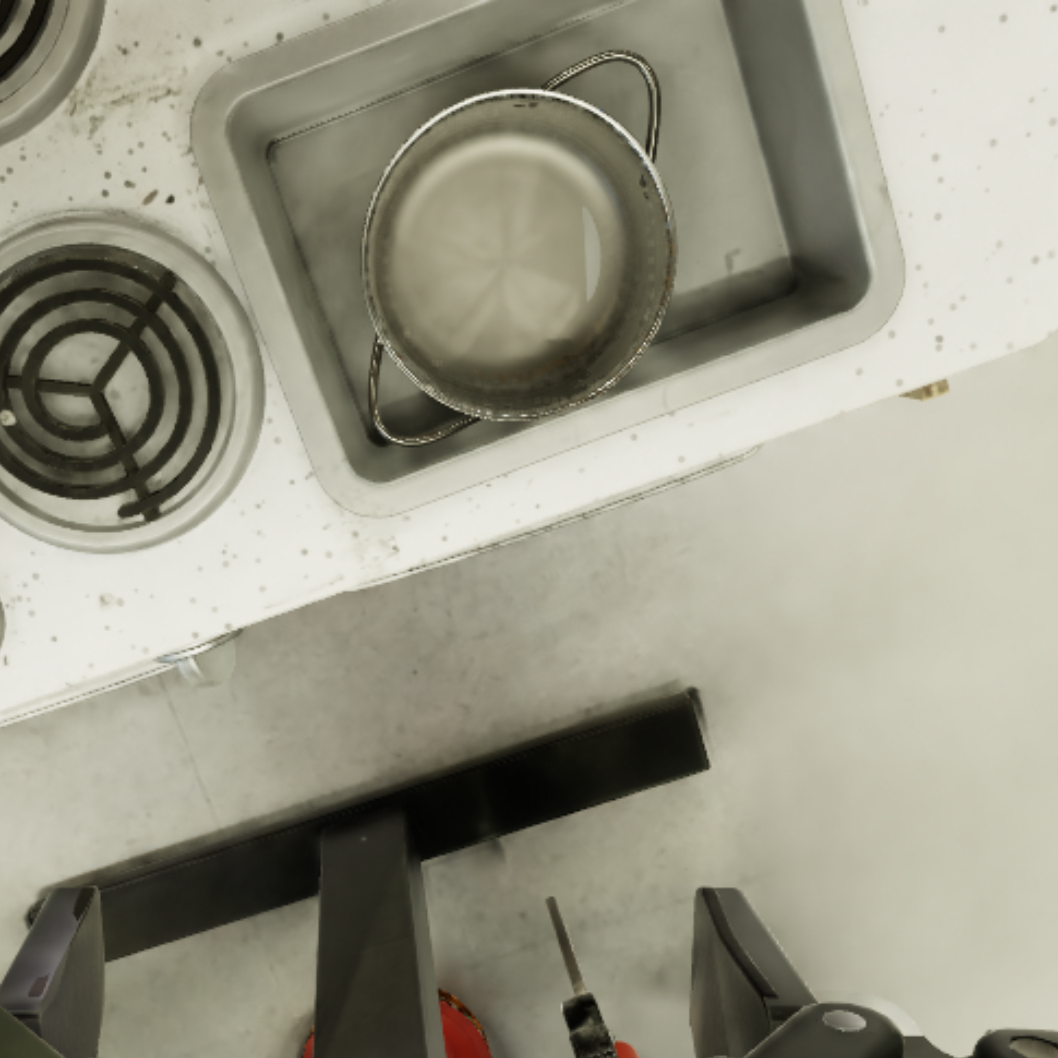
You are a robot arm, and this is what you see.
Exceeds 300 mm in width: the silver pot? Answer: no
the depth at the silver pot, in mm? Tell me briefly. Answer: About 624 mm from the camera.
